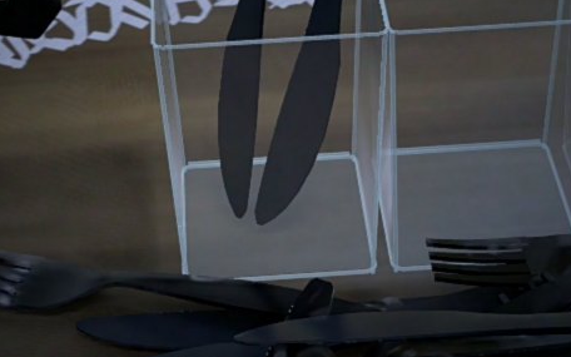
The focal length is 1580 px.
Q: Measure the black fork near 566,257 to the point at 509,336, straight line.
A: Approximately 6.5 cm.
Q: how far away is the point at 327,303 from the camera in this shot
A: Approximately 48.6 cm.
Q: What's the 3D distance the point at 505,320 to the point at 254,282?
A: Approximately 9.8 cm.
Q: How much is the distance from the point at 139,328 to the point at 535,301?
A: Approximately 13.6 cm.
